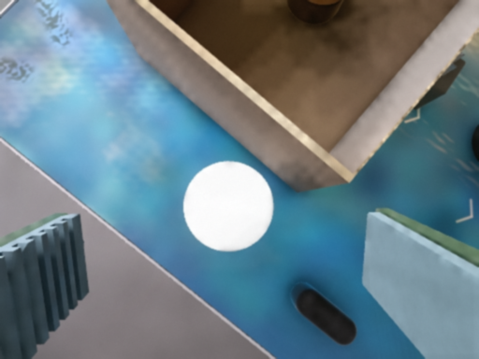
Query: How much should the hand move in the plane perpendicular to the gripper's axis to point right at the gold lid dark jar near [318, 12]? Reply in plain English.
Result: You'd go 8.5 centimeters to the right and 14.3 centimeters up.
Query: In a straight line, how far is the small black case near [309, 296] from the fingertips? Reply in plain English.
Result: roughly 16.2 centimeters
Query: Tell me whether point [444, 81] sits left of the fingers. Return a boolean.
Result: false
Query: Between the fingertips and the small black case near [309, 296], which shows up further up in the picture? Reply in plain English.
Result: The fingertips are further up in the picture.
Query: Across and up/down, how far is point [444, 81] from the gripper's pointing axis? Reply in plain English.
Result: To center point [444, 81] on the tool axis, the gripper moves 18.5 centimeters to the right and 7.5 centimeters up.
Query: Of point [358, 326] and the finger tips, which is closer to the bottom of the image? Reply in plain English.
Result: Point [358, 326] is nearer the bottom of the image than the finger tips.
